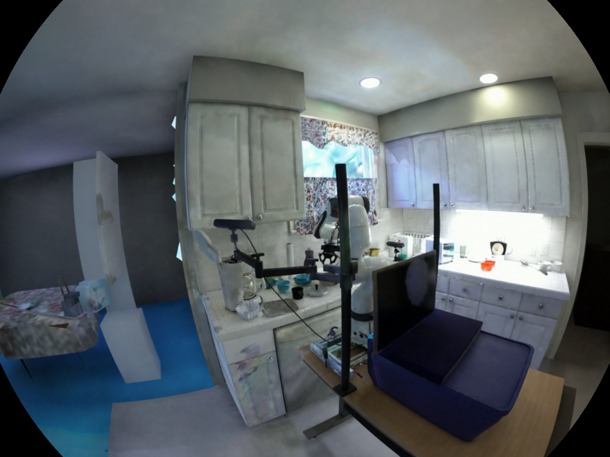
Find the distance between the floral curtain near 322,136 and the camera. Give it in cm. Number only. 189.3
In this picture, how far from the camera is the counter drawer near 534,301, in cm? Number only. 97.7
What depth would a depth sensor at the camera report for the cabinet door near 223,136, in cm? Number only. 122.3
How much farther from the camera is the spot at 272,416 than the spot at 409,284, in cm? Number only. 50.7
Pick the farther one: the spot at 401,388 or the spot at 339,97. spot at 339,97
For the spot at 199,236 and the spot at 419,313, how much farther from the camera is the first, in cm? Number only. 35.5
